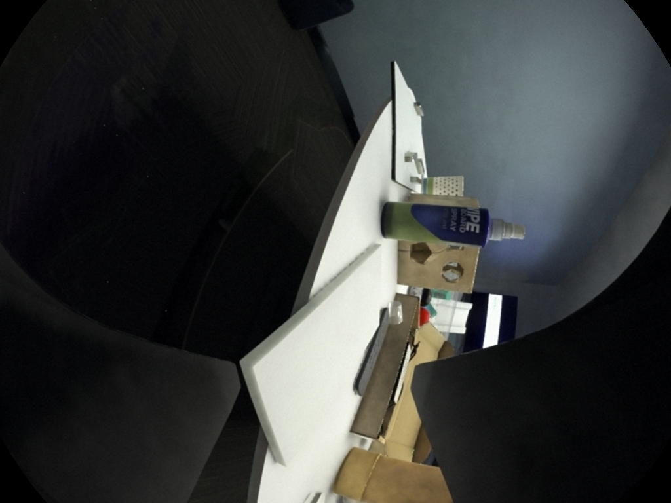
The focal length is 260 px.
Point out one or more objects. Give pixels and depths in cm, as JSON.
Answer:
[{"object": "dark gray remote control", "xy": [380, 331], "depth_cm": 36.8}, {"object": "small whiteboard", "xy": [412, 139], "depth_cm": 48.3}, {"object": "white rectangular slab", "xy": [291, 361], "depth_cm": 15.4}, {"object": "whiteboard spray bottle", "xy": [402, 226], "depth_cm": 31.9}]

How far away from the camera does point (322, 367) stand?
19.6 centimetres

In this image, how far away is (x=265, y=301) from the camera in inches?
51.47

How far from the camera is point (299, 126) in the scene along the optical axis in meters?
1.43

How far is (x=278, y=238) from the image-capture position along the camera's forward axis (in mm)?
1394

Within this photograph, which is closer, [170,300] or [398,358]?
[398,358]

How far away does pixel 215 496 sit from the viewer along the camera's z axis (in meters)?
0.93

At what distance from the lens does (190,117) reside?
79.0cm

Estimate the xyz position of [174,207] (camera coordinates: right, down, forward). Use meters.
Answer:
(-0.569, -0.154, 0.807)

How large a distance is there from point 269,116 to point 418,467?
1.43 m

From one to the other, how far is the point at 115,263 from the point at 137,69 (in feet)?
2.08

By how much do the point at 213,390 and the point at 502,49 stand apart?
1.89 m

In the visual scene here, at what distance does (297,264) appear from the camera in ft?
5.25

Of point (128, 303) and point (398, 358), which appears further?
point (128, 303)

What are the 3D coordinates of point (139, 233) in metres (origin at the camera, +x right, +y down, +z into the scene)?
(-0.634, -0.058, 0.689)

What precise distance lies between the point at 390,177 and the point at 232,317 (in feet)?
3.37

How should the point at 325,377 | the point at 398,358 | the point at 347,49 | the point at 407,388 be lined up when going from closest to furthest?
the point at 325,377, the point at 398,358, the point at 407,388, the point at 347,49

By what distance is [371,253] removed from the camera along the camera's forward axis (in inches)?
11.18
